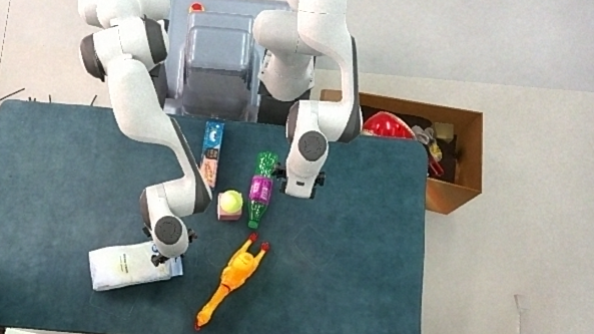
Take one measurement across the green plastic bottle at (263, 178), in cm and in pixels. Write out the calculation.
Actual span ≈ 22.5 cm
Opposite edges: (254, 221), (269, 151)
Apparent span = √((269 − 254)² + (221 − 151)²) = 72 px
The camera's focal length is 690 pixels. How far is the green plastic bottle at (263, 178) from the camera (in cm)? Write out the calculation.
Depth = focal length × actual span / apparent span = 690 × 22.5 / 72 = 215.6 cm
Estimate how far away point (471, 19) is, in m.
3.148
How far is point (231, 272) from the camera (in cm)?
210.1
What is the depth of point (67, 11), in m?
3.116
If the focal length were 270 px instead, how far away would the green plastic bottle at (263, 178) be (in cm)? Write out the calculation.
Depth = focal length × actual span / apparent span = 270 × 22.5 / 72 = 84.4 cm
